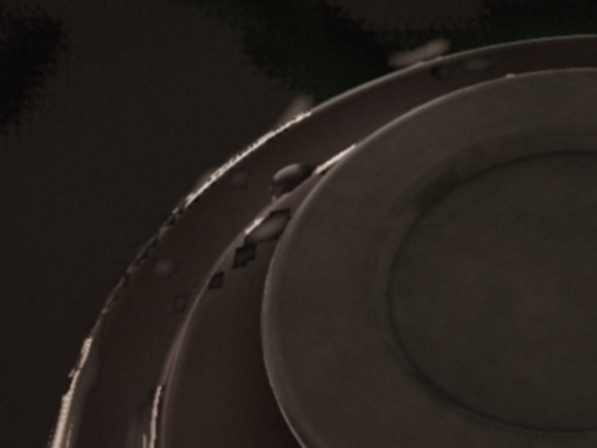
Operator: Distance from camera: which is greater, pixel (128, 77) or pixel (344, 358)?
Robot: pixel (128, 77)
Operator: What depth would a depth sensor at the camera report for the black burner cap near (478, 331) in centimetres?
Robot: 16.2
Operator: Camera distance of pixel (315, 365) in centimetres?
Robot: 16.1
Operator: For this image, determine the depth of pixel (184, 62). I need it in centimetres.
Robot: 25.5
